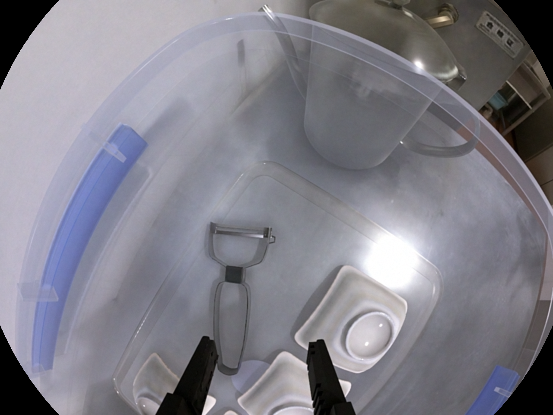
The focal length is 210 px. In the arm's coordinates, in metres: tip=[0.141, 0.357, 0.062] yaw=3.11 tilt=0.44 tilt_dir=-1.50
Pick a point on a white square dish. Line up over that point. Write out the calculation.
White square dish: pixel (367, 313)
Where the gripper would land: (273, 313)
Offset right in the picture ~ 0.068 m
Offset up in the picture ~ 0.006 m
Picture right, in the arm's axes = (cos(yaw), sin(yaw)) = (cos(3.11), sin(3.11)) = (-1.000, 0.032)
Picture up, in the arm's axes = (-sin(yaw), cos(yaw)) = (-0.032, -1.000)
Move = offset right * picture right + offset up * picture up = 0.068 * (-1.000, 0.032) + 0.006 * (-0.032, -1.000) = (-0.068, -0.004) m
New position = tip + move = (0.141, 0.357) + (-0.068, -0.004) = (0.073, 0.353) m
Distance to move = sqrt((-0.068)**2 + (-0.004)**2) = 0.068 m
Lined up to begin with (within 0.02 m)? 0.068 >= 0.02, so no
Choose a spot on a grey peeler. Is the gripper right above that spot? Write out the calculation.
Grey peeler: pixel (233, 275)
Where the gripper would land: (273, 313)
Offset right in the picture ~ -0.032 m
Offset up in the picture ~ 0.034 m
Picture right, in the arm's axes = (cos(yaw), sin(yaw)) = (cos(3.11), sin(3.11)) = (-1.000, 0.032)
Picture up, in the arm's axes = (-sin(yaw), cos(yaw)) = (-0.032, -1.000)
Move = offset right * picture right + offset up * picture up = -0.032 * (-1.000, 0.032) + 0.034 * (-0.032, -1.000) = (0.031, -0.035) m
New position = tip + move = (0.141, 0.357) + (0.031, -0.035) = (0.172, 0.322) m
Distance to move = sqrt(0.031**2 + (-0.035)**2) = 0.047 m
Lined up (within 0.02 m)? 0.047 >= 0.02, so no
